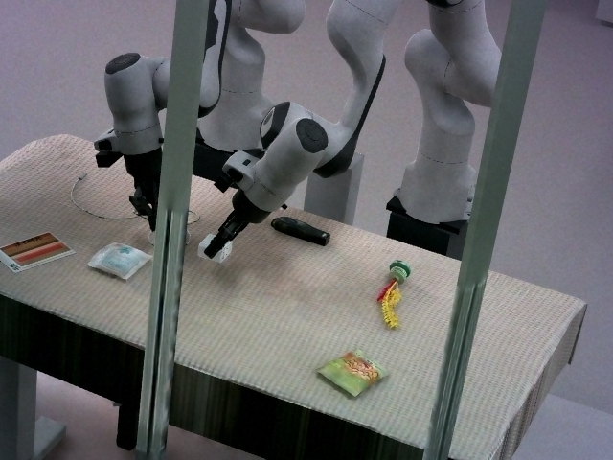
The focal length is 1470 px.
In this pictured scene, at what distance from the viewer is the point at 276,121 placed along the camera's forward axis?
8.819 ft

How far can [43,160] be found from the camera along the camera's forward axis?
10.347ft

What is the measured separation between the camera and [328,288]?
9.389 feet

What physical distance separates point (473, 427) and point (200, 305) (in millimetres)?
572

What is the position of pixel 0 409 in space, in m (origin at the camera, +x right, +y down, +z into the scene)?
(-0.678, 0.398, 3.245)

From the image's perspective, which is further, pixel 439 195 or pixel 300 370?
pixel 439 195

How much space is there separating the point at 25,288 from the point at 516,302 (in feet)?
3.142

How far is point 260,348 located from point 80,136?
7.468 feet

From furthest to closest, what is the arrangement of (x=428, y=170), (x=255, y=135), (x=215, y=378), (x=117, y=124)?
(x=255, y=135) > (x=428, y=170) > (x=117, y=124) > (x=215, y=378)

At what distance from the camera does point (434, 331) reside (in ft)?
9.130

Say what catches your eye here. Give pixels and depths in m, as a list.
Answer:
- black hair clipper (287, 222): 3.005 m
- striped card (31, 259): 2.817 m
- green snack bag (353, 367): 2.611 m

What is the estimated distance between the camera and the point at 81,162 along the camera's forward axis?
3.168 m

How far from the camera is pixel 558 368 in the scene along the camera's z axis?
9.656ft

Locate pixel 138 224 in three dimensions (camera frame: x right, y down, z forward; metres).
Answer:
(-0.342, -0.011, 2.977)

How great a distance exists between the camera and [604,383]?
3960mm

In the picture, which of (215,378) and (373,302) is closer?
(215,378)

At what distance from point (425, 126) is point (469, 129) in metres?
0.092

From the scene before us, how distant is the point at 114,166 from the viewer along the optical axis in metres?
3.171
